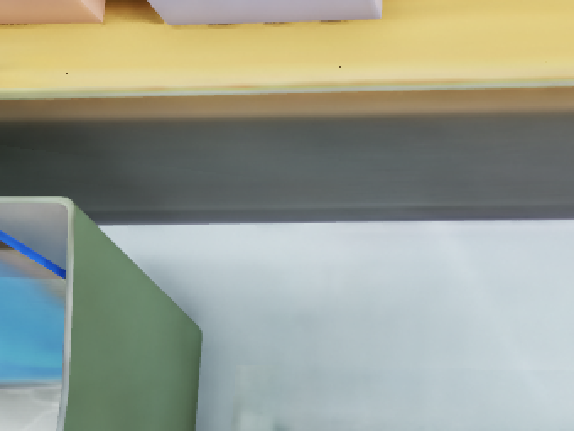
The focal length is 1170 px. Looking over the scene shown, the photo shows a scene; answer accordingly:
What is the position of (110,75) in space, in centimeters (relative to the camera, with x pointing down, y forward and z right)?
(-2.2, 18.7, -2.7)

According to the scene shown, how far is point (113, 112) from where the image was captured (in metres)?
0.213

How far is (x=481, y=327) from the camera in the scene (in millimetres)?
290

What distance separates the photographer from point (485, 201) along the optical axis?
274 millimetres

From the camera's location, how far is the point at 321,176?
25.5cm

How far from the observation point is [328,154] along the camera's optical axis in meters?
0.236

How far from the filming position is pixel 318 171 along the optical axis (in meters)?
0.250

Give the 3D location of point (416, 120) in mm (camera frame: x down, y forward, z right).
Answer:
(-17, 210, 23)

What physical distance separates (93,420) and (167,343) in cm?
5.3

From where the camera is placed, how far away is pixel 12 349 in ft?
0.879

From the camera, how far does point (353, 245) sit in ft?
0.989

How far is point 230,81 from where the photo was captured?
18.3 centimetres

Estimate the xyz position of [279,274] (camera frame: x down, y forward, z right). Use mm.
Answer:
(15, 304, -1)
